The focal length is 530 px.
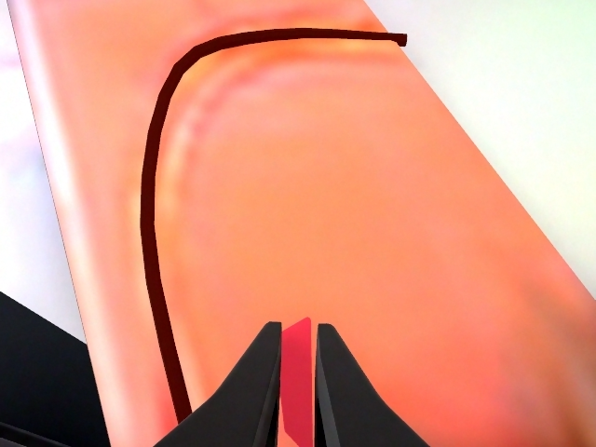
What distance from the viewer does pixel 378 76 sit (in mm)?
164

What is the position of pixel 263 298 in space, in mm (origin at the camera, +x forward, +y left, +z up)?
(139, 9, -20)

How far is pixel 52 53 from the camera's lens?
0.551ft

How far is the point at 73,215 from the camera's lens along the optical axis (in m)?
0.15

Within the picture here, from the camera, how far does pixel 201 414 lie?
69mm

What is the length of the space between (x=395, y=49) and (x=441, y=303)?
0.08 metres

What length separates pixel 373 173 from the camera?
0.15 m

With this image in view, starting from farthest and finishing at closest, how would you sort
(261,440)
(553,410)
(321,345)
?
(553,410)
(321,345)
(261,440)

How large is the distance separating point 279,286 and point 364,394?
0.07m

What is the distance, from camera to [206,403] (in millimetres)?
72

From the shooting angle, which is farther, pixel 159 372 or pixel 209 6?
pixel 209 6

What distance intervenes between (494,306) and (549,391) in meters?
0.02

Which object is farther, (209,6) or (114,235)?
(209,6)

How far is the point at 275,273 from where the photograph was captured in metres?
0.14

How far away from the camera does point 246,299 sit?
0.14 metres

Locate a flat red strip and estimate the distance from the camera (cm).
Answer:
(303, 419), 10.8 cm

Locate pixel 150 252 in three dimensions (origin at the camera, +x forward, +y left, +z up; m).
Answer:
(0.141, 0.040, -0.008)

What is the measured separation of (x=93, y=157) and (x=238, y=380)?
0.329 feet
